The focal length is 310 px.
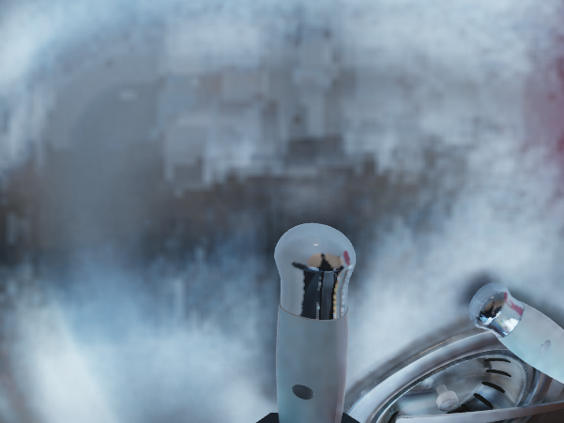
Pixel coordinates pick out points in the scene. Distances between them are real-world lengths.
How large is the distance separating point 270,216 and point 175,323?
44 millimetres

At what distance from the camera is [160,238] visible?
0.252 ft

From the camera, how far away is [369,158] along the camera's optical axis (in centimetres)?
6.8

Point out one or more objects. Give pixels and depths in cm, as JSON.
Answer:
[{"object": "white handled fork", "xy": [500, 318], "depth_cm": 6.8}, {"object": "steel utensil", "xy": [470, 416], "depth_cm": 10.7}, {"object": "knife", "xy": [322, 378], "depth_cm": 5.8}]

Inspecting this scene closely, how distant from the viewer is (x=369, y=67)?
60mm

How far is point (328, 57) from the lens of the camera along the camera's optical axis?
60 millimetres

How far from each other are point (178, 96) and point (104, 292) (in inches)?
2.38

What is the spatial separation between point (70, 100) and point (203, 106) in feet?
0.125

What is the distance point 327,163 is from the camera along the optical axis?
69 mm

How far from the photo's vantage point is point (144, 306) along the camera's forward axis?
8.2 centimetres

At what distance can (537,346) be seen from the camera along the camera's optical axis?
0.068 m

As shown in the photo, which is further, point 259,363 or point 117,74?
point 259,363

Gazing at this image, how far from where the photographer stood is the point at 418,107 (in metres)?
0.063

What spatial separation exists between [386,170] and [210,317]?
6.1 centimetres

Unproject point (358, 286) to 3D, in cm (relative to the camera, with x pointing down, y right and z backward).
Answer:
(2.0, 2.0, -7.9)

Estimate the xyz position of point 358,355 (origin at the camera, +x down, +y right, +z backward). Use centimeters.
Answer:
(4.5, 2.3, -8.7)

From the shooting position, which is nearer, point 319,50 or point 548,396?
point 319,50
